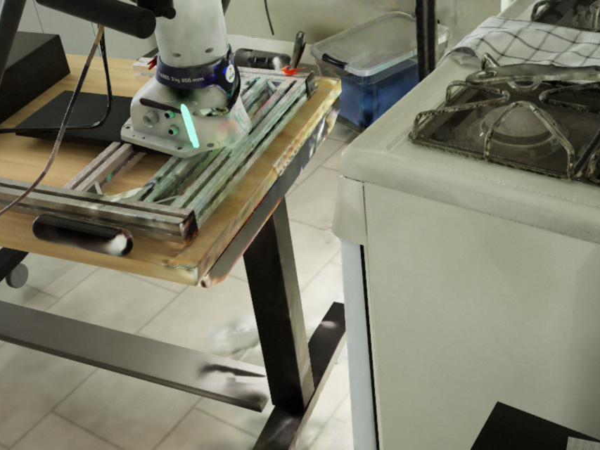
| d(the surface at (572, 278), the surface at (392, 264)) (millimeters) | 236 |
| farther from lens, the surface at (556, 49) or the grate @ (591, 168) | surface at (556, 49) |
| the surface at (304, 447) range from camera (millimeters) | 1754 |
| the surface at (392, 264) depth from viewpoint (millimeters) | 1020 |
| the grate @ (591, 168) / the surface at (573, 96) distance (millimeters) | 212 |
| closer to camera (the surface at (572, 278) vs the surface at (164, 297)) | surface at (572, 278) |
| dist the surface at (304, 447) to the surface at (164, 297) (millimeters) | 684 |
| the surface at (41, 42) vs the surface at (573, 96) farther | surface at (41, 42) |
